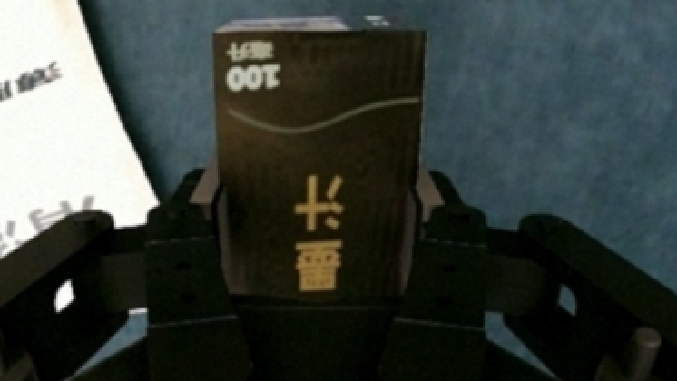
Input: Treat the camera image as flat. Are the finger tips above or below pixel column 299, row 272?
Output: above
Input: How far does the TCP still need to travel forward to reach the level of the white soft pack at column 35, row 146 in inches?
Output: approximately 2.0 in
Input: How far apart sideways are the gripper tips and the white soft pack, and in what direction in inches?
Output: left: 4.4 in
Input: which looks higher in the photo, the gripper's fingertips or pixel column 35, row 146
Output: pixel column 35, row 146
